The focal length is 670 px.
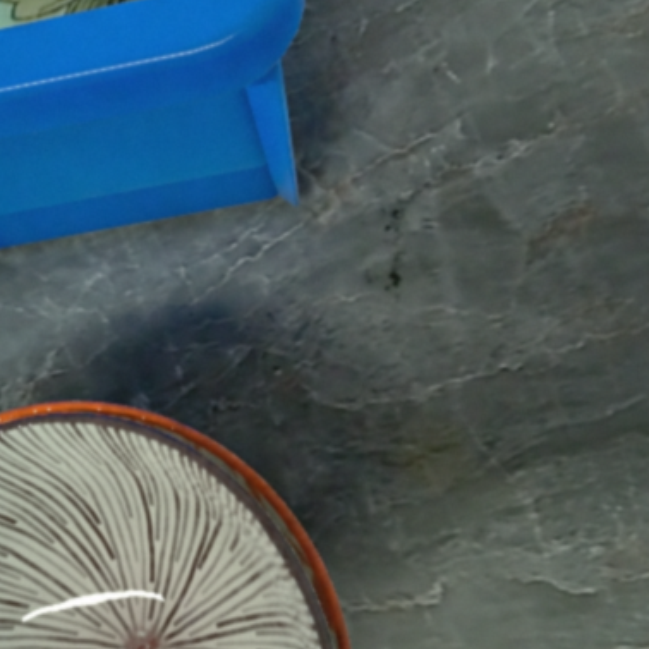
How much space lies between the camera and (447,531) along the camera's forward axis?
7.27 inches

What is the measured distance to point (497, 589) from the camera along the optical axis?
0.181m

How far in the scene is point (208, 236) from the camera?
0.207 meters

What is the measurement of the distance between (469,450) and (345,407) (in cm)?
3.6

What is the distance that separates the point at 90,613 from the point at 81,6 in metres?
0.178

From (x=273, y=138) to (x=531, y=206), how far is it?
3.27 inches

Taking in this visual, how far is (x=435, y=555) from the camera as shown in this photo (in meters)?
0.184

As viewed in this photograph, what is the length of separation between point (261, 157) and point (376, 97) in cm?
5.3

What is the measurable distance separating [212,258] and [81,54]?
3.96 inches

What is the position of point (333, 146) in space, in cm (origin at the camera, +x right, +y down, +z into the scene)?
(0.3, -5.4, 20.8)

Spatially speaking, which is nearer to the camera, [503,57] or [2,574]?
[2,574]

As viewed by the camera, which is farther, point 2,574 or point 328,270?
point 328,270

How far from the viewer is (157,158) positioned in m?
0.168

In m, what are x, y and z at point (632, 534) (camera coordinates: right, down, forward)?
(0.082, 0.056, 0.181)

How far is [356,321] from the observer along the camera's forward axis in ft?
0.649

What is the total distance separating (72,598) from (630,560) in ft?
0.485

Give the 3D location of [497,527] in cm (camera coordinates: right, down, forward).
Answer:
(4.7, 5.6, 18.4)

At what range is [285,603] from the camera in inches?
5.57

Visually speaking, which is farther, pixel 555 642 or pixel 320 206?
pixel 320 206

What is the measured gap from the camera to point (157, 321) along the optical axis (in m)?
0.203

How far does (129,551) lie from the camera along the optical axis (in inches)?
6.62
